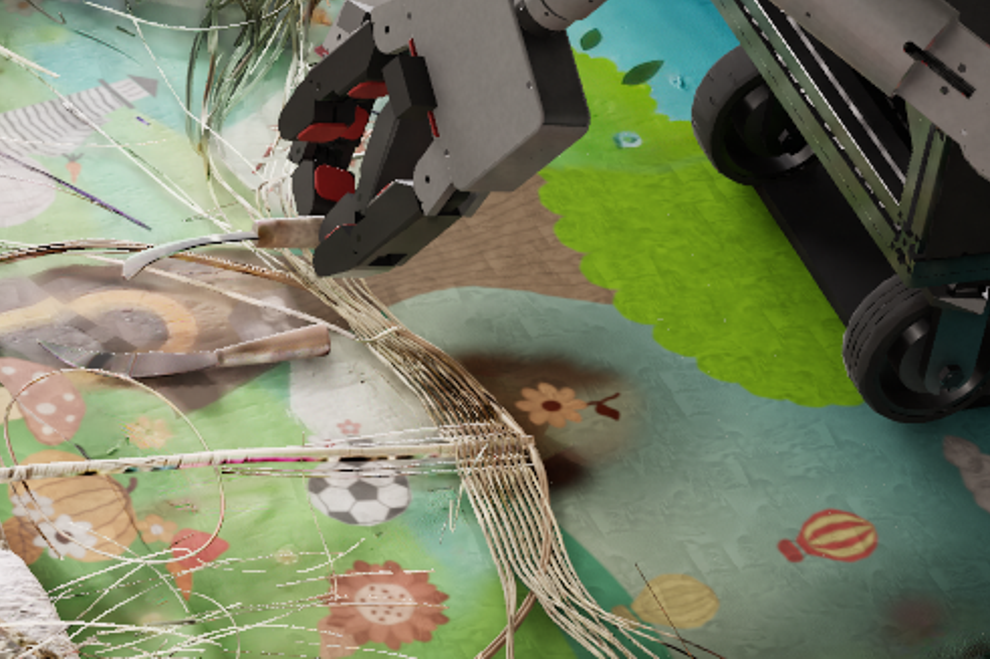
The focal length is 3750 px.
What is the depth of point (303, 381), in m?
3.011
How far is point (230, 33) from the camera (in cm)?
339.0
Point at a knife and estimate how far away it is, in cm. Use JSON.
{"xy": [297, 349], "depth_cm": 301.6}
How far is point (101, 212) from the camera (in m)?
3.154
